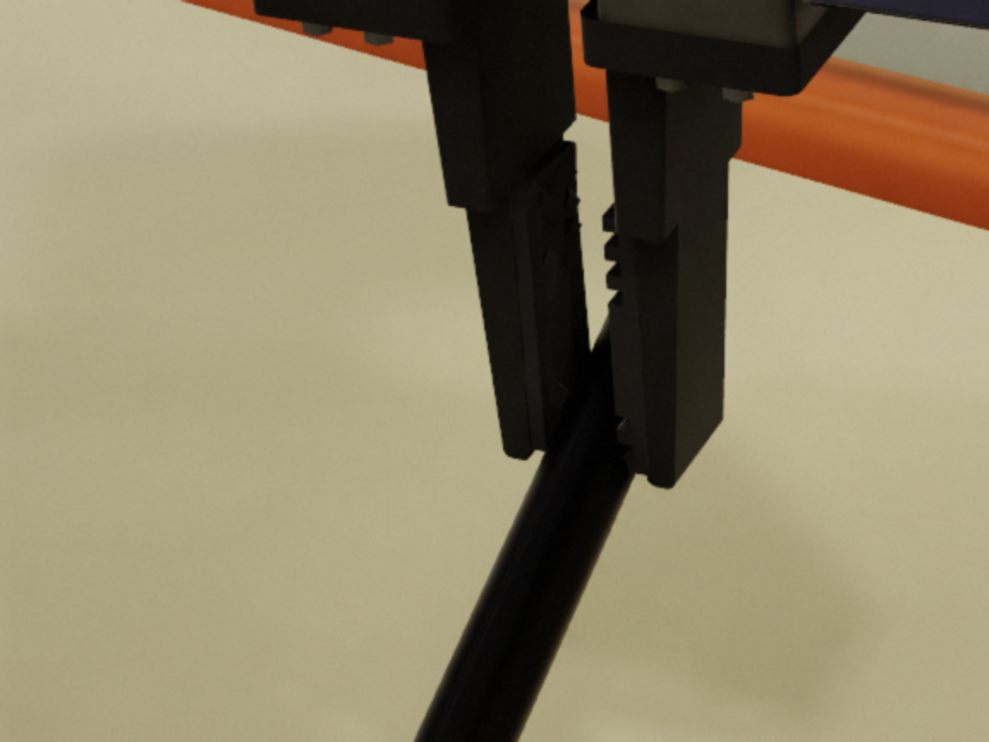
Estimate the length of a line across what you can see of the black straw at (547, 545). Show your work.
Actual size ≈ 1.1 cm
Edges: (509, 528), (593, 566)
Size in pixels = √((593 - 509)² + (566 - 528)²) = 92 px
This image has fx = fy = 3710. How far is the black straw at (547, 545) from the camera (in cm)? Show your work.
Depth = focal length × actual size / size in pixels = 3710 × 1.1 / 92 = 44.4 cm
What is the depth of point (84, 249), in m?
0.771
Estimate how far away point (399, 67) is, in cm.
86.7
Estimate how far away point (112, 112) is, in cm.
84.8
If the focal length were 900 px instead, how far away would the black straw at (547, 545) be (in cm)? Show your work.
Depth = focal length × actual size / size in pixels = 900 × 1.1 / 92 = 10.8 cm
